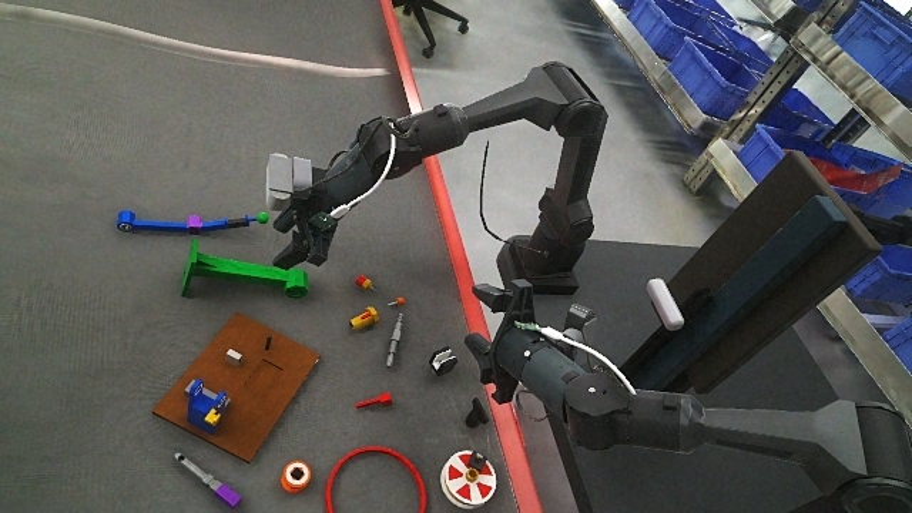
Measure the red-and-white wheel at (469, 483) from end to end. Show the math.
True span ≈ 7.2 cm
Edges: (455, 454), (481, 505)
Apparent span = √((481 − 455)² + (505 − 454)²) = 57 px
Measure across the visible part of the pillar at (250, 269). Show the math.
True span ≈ 16.5 cm
Edges: (184, 268), (303, 270)
Apparent span = √((303 − 184)² + (270 − 268)²) = 119 px
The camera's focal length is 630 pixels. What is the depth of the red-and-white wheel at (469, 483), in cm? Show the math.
Distance = focal length × true span ÷ apparent span = 630 × 7.2 ÷ 57 = 79.6 cm
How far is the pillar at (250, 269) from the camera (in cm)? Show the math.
Distance = focal length × true span ÷ apparent span = 630 × 16.5 ÷ 119 = 87.4 cm
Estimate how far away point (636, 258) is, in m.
1.340
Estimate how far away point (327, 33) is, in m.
1.448
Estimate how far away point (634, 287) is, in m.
1.277
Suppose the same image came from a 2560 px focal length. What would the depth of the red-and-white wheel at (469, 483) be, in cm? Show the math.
Distance = focal length × true span ÷ apparent span = 2560 × 7.2 ÷ 57 = 323.4 cm
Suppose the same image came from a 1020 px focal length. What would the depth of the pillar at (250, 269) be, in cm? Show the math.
Distance = focal length × true span ÷ apparent span = 1020 × 16.5 ÷ 119 = 141.4 cm
